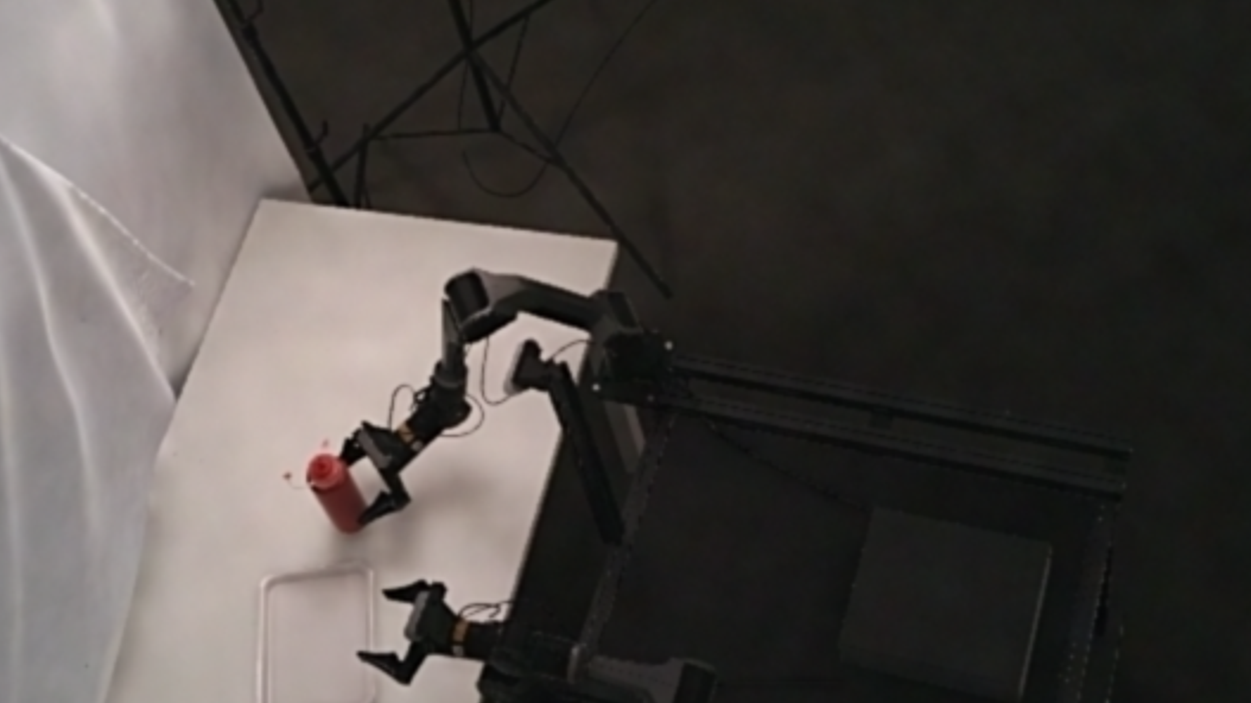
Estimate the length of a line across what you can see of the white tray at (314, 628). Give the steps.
Physical size ≈ 19.3 cm
Opposite edges: (258, 643), (375, 643)
Size in the image = 375 - 258 = 117 px
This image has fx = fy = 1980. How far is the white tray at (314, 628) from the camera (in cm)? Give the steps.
Depth = focal length * physical size / size in the image = 1980 * 19.3 / 117 = 326.6 cm
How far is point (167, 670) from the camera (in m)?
3.190
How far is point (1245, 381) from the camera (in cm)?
382.6
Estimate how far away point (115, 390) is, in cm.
309.2
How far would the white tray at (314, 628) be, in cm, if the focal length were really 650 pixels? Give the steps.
Depth = focal length * physical size / size in the image = 650 * 19.3 / 117 = 107.2 cm
